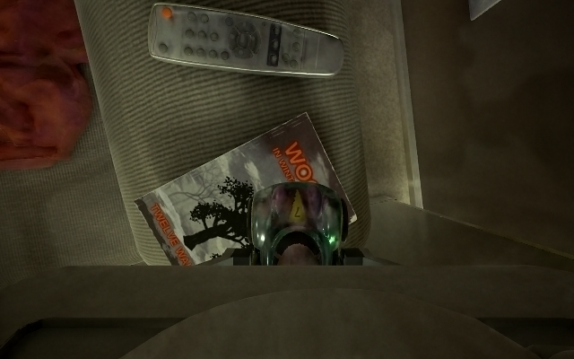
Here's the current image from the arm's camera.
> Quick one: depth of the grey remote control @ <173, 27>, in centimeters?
23.7
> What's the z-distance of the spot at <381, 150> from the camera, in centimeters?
98.0
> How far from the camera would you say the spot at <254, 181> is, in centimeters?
25.0
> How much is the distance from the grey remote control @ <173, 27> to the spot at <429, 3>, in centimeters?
78.4
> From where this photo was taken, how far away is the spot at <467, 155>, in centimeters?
69.4
